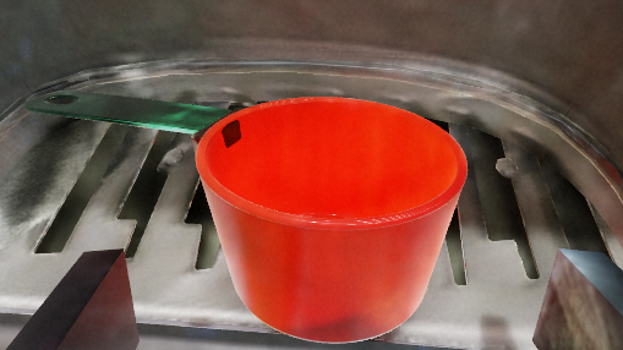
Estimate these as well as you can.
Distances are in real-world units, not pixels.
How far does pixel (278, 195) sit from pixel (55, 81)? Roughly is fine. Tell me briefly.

It's about 9 cm.

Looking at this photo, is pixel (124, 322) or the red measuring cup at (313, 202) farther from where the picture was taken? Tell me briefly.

My answer is the red measuring cup at (313, 202).

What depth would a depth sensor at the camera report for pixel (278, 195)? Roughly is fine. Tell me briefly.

It's roughly 14 cm from the lens.

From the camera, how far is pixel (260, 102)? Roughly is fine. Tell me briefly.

17 cm, roughly.

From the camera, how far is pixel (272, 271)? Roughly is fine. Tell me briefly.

Around 9 cm.

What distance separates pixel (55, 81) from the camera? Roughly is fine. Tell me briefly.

Pixel (55, 81) sits about 16 cm away.

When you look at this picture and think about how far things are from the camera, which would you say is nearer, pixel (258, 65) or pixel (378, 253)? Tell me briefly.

That's pixel (378, 253).

